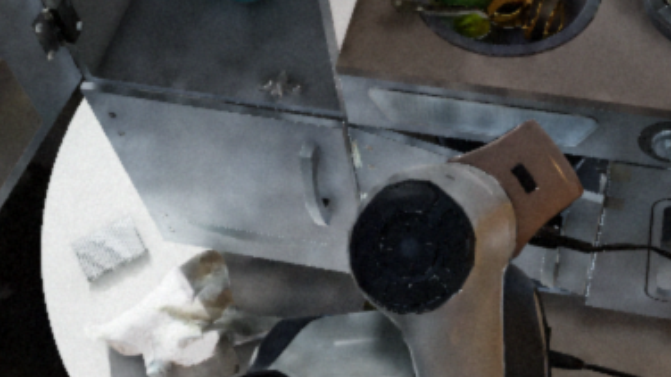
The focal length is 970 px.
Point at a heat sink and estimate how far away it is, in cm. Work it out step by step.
Location: (97, 245)
Endpoints: (78, 262), (139, 232)
Size in the image = √((139 - 78)² + (262 - 232)²) = 68 px
Actual size ≈ 8.0 cm
Depth = focal length × actual size / size in the image = 970 × 8.0 / 68 = 114.1 cm
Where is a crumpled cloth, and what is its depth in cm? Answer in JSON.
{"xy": [195, 322], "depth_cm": 110.3}
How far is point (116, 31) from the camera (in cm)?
93.7
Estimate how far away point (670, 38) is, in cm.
80.8
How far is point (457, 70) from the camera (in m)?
0.80
